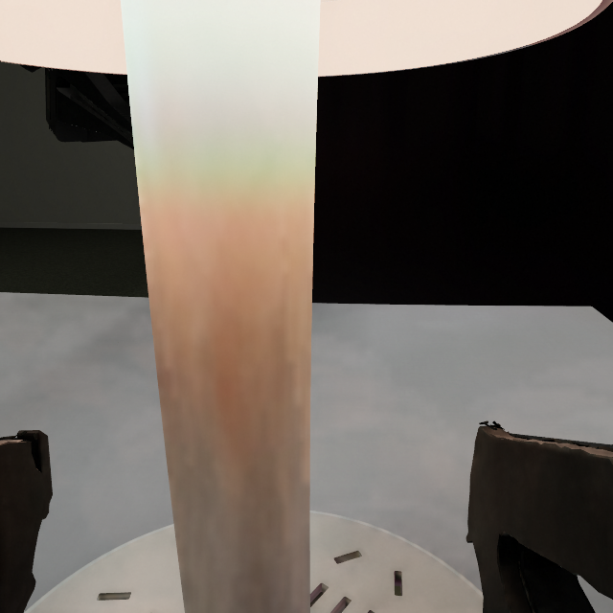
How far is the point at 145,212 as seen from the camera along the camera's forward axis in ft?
0.222

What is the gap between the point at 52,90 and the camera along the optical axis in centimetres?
33.3

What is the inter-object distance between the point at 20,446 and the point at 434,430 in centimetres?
21.4

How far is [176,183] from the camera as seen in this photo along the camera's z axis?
0.205 feet

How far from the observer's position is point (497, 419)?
0.260 meters

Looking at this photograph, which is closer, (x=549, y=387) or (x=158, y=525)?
(x=158, y=525)

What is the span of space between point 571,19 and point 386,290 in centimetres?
137.9

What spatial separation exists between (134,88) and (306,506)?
0.063m

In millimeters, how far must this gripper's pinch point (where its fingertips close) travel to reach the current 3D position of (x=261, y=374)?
13

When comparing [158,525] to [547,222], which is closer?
[158,525]

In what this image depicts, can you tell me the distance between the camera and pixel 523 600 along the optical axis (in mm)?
55

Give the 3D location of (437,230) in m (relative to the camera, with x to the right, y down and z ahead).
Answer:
(0.321, -0.187, 1.338)

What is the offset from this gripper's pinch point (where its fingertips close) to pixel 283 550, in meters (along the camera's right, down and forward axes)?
(0.003, 0.014, 0.011)

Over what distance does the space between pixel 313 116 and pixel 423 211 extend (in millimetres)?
1338

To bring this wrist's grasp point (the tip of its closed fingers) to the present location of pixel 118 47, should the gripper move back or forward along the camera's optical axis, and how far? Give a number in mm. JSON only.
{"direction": "forward", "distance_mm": 32}

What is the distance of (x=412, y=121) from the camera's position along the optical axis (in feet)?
4.400

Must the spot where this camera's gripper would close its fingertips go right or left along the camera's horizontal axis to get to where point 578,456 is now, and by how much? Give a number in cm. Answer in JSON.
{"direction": "right", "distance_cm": 2.7}

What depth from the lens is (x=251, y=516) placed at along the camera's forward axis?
7.5 cm

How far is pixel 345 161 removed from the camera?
4.660 feet

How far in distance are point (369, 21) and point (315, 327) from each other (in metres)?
0.294

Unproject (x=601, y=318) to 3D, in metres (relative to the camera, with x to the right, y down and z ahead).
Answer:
(0.217, 0.009, 0.399)

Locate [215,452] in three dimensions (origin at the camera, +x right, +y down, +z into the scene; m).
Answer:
(-0.012, 0.019, 0.072)

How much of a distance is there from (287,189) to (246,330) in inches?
0.71

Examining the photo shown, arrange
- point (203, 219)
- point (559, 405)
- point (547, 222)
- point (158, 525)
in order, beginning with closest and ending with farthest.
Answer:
point (203, 219)
point (158, 525)
point (559, 405)
point (547, 222)

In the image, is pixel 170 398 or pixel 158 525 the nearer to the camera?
pixel 170 398

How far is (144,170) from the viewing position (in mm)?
65

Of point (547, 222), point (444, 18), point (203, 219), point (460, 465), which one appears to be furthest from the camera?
point (547, 222)
